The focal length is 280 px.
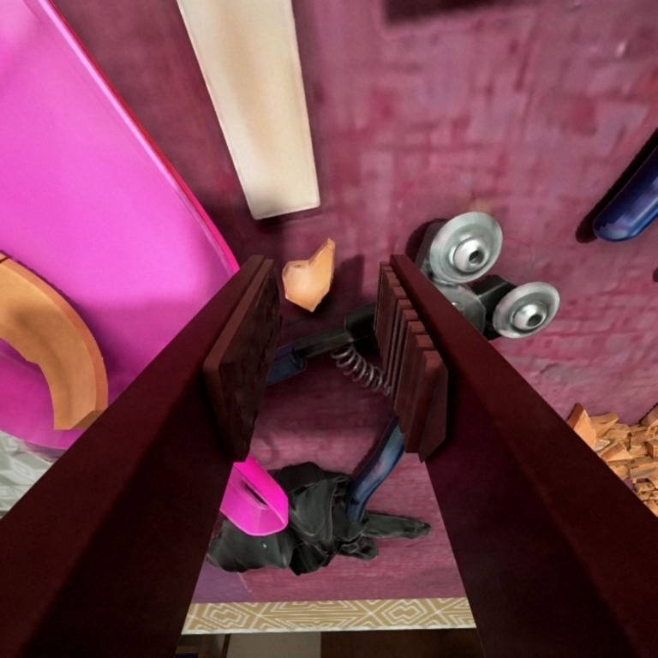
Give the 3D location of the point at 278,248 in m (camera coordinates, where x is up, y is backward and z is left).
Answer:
(0.030, -0.102, 0.019)

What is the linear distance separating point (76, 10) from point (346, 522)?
0.258 metres

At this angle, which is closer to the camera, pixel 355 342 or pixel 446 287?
pixel 446 287

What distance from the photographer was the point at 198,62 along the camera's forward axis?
0.072 m

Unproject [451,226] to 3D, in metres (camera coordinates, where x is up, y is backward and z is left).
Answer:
(0.030, -0.081, -0.036)

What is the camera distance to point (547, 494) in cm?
2.1

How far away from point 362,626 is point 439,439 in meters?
0.501

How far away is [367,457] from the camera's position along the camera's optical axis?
0.169m

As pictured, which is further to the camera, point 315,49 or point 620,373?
point 620,373

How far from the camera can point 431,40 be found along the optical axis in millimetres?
73

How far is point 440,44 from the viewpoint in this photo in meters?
0.074

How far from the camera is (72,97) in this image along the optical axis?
0.077 meters

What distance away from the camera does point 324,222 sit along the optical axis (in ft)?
0.319

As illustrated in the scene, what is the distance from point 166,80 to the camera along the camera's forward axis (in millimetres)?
77

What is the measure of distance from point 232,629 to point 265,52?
0.564 m

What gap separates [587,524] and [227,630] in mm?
543

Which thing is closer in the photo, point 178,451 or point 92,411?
point 178,451
